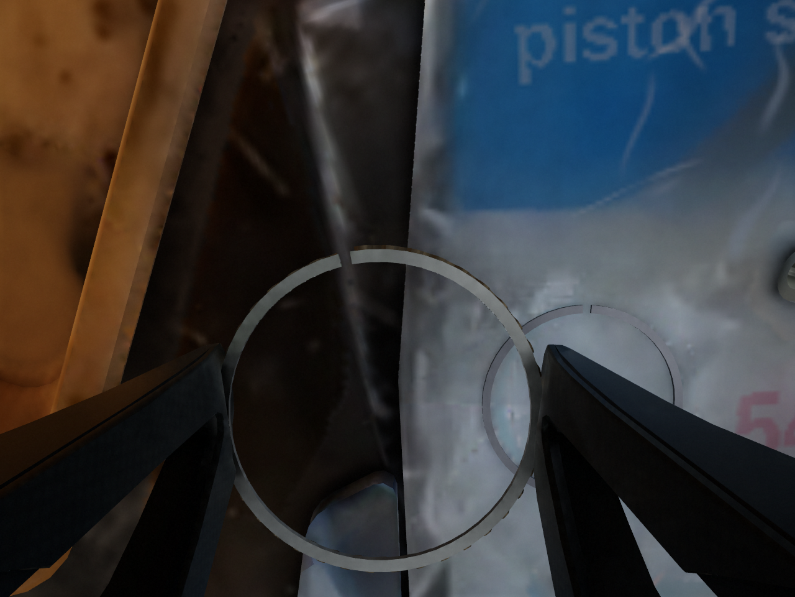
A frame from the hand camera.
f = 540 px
Input: How much left-right adjustment before the fingers are lined up with pixel (524, 380)? Give it in cm.
Output: right: 4 centimeters
Input: How much left-right adjustment before the fingers are lined up with pixel (497, 405)? Give it in cm.
Output: right: 3 centimeters
Input: How much left-right adjustment before the fingers are lined up with pixel (777, 87)? Give it in cm.
Output: right: 9 centimeters
Input: what is distance of pixel (497, 405) to the camera
Give it in cm.
Output: approximately 14 centimeters
Input: How deep is pixel (777, 87) relative to the fingertips, in the gripper's pointing direction? Give it in cm.
Output: approximately 7 centimeters
